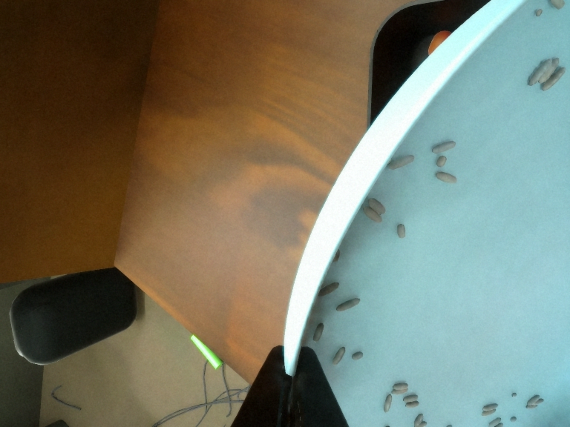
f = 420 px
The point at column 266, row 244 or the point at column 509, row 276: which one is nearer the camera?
The point at column 509, row 276
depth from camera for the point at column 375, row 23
27.8 centimeters
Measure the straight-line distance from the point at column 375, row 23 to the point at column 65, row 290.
155.5 centimeters
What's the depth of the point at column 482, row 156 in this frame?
9.8 centimeters
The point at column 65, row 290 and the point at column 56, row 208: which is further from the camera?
The point at column 65, row 290
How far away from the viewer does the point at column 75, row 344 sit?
152.7 centimeters
